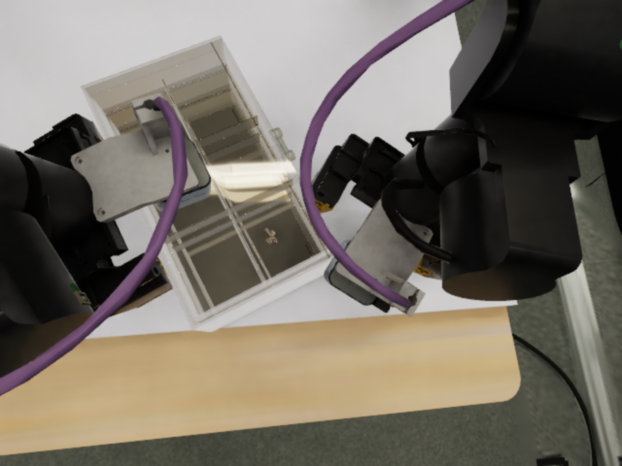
(1) What depth would a depth sensor at the camera report for the spot at (x=515, y=172)? Reply in plain English.
Solution: It's 19.4 cm away.
(2) What's the length of the vector from the spot at (x=39, y=428) to the spot at (x=515, y=172)? Reply in plain English.
Solution: Approximately 45.6 cm.
(3) How far away does the spot at (x=481, y=146) sit from the point where this was shot? Reply in plain English.
Solution: I'd estimate 20.3 cm.
(4) Of the spot at (x=73, y=292) and the spot at (x=123, y=351), which one is farther from the camera? Reply in plain English.
Solution: The spot at (x=123, y=351), I'd say.
(5) If I drew a straight line from the spot at (x=123, y=351) to the spot at (x=155, y=149), how long would it be? Reply in plain English.
Solution: About 23.8 cm, straight-line.
(6) Depth reading at the spot at (x=155, y=149)? Reply in plain English.
Solution: 26.2 cm.
(7) how far away is the spot at (x=360, y=277) from the camera in this shot
Reply in plain English.
Solution: The camera is 21.7 cm from the spot at (x=360, y=277).
